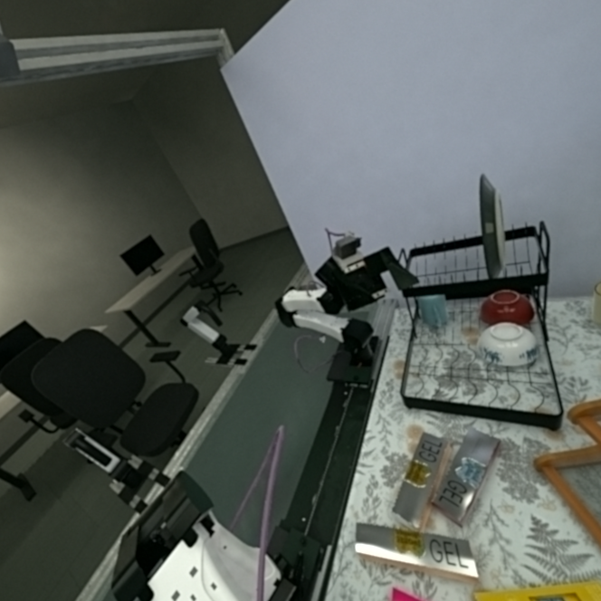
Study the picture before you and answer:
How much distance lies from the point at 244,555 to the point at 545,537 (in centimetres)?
48.7

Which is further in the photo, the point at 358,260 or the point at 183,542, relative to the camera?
the point at 358,260

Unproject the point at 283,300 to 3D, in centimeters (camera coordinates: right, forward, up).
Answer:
(-8.3, 92.1, -2.0)

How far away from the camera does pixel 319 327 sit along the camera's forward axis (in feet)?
2.980

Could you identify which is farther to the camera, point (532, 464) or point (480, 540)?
point (532, 464)

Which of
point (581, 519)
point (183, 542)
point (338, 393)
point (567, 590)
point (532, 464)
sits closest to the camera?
point (183, 542)

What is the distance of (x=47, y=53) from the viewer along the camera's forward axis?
1.405ft

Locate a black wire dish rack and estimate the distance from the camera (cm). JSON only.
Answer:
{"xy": [475, 287], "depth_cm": 67.7}

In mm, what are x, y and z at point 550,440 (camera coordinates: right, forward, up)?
(464, 599, -287)

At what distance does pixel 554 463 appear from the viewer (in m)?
0.544

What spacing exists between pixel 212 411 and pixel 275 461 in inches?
31.42

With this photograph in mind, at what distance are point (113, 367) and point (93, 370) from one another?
116 mm

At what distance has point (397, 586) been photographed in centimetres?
46.9

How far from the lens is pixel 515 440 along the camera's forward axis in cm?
61.4

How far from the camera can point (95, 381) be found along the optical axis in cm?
140.2

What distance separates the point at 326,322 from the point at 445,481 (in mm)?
476

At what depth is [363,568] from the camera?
0.497 meters

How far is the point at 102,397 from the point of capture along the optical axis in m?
1.407
